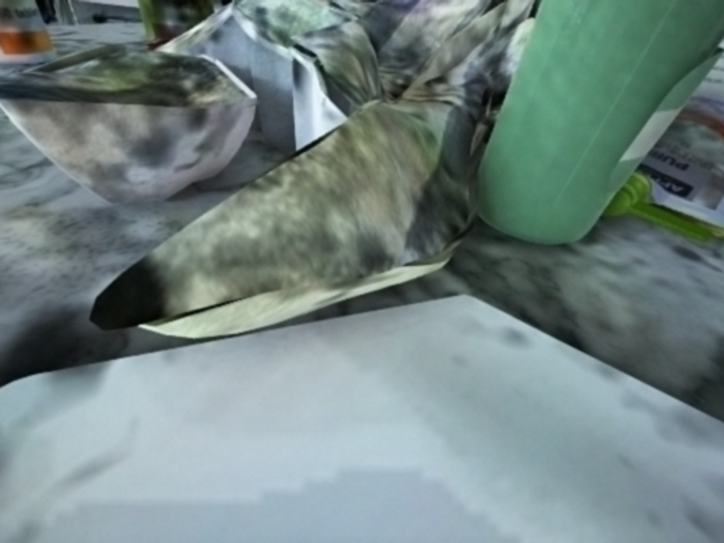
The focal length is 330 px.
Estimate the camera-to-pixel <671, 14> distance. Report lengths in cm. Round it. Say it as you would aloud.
nine centimetres
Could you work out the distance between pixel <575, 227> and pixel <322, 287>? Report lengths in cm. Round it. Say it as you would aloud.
eleven centimetres
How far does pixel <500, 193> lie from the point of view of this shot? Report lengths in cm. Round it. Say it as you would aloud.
thirteen centimetres
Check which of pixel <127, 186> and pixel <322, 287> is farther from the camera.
pixel <127, 186>
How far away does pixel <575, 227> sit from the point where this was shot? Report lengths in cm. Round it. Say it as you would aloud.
thirteen centimetres
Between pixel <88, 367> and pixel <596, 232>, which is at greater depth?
pixel <596, 232>
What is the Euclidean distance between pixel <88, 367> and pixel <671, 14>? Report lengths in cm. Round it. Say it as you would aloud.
fifteen centimetres
